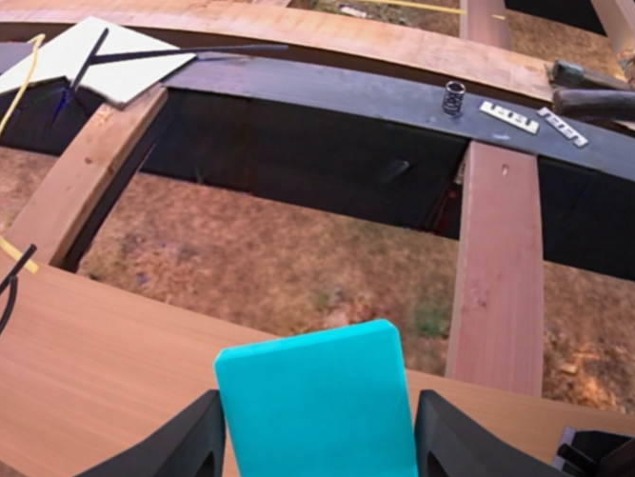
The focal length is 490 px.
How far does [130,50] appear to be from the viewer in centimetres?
69.2

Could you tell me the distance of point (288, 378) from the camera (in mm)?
105

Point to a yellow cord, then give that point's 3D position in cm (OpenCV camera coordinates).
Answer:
[34, 48], at (-47.7, -32.5, 70.0)

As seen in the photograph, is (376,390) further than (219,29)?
No

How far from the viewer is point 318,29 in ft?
2.747

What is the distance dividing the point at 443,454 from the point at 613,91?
32.63 inches

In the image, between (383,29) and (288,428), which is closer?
(288,428)

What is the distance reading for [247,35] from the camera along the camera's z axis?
0.826 metres

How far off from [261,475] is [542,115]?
0.652 m

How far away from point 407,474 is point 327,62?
0.794m

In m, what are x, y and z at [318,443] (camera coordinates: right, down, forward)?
(0.000, 0.046, 0.106)

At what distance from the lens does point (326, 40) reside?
815 mm

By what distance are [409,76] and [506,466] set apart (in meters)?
0.795

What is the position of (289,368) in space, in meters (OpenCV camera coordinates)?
(-0.006, 0.028, 0.105)

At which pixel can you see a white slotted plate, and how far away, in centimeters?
(502, 117), 61.6 centimeters

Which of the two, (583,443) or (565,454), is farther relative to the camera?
(583,443)

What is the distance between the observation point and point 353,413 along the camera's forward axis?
0.106m

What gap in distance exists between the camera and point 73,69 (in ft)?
2.185

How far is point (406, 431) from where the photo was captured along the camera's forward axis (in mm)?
107
